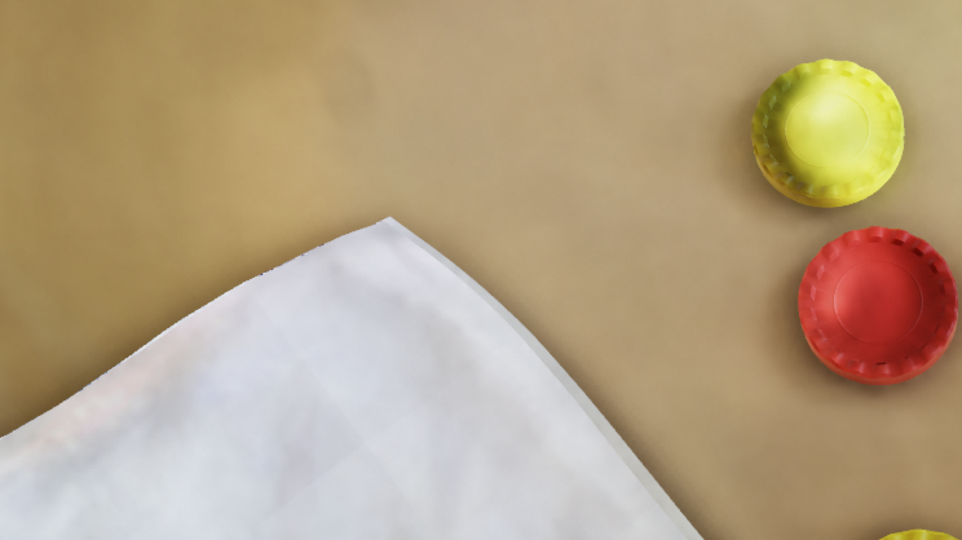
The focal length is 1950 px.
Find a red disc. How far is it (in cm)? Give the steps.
Location: (869, 293)
Endpoints: (799, 305), (958, 305)
Apparent span = 958 - 799 = 159 px
True span ≈ 3.1 cm
Distance from the camera = focal length × true span / apparent span = 1950 × 3.1 / 159 = 38.0 cm
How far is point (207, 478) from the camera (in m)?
0.370
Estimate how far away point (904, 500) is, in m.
0.371
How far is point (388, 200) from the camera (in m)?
0.411
